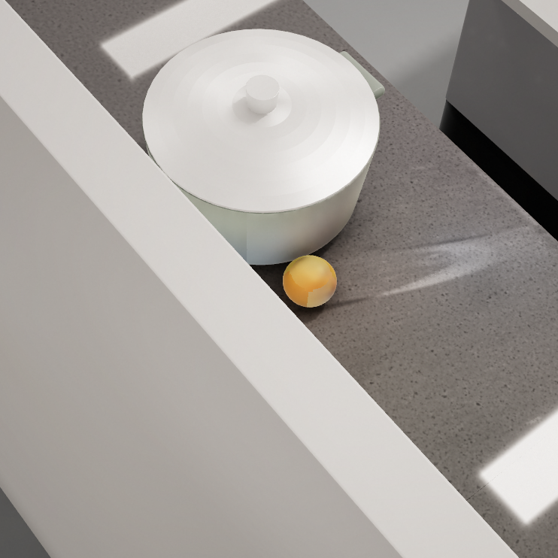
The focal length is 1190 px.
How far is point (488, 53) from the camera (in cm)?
209.2
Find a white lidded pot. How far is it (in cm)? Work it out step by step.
Position in the image: (295, 106)
Endpoints: (143, 121), (379, 121)
Size in pixels = 379 - 143 = 236 px
True size ≈ 25.5 cm
Distance = focal length * true size / size in pixels = 1190 * 25.5 / 236 = 128.6 cm
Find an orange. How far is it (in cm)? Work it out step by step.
Position in the image: (309, 289)
Endpoints: (282, 281), (336, 281)
Size in pixels = 336 - 282 = 54 px
True size ≈ 5.9 cm
Distance = focal length * true size / size in pixels = 1190 * 5.9 / 54 = 130.0 cm
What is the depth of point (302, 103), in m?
1.284
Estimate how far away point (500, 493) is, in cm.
121.6
